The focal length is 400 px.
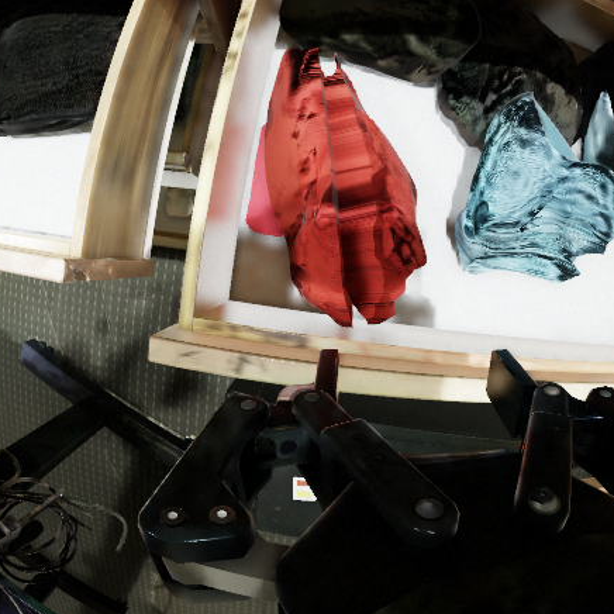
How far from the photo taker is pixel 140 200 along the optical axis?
41.1 cm

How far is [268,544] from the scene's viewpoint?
0.249 feet

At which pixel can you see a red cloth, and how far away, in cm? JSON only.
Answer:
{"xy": [341, 149], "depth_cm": 36.5}

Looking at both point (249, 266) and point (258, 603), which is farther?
point (258, 603)

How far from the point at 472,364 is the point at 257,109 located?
0.350m

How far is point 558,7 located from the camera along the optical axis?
351 millimetres

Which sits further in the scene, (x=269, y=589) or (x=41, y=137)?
(x=41, y=137)

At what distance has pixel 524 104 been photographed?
30.3cm

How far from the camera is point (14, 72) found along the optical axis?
1.115 ft

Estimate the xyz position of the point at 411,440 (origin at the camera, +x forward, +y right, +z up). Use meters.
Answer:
(0.570, 0.154, -0.203)

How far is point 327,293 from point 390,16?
28.4cm

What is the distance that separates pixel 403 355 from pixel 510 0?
43.4 centimetres

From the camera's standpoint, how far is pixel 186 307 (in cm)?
30.9

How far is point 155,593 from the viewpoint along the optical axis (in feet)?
3.701

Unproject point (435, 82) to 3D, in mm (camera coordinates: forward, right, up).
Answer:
(426, 158, 279)

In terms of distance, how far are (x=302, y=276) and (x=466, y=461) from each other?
0.307 meters

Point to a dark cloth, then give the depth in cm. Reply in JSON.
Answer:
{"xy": [366, 30], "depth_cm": 34.0}

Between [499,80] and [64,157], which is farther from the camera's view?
[64,157]

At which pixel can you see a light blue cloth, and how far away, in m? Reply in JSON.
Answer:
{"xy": [528, 223], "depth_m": 0.358}

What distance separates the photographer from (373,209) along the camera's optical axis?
0.354 m
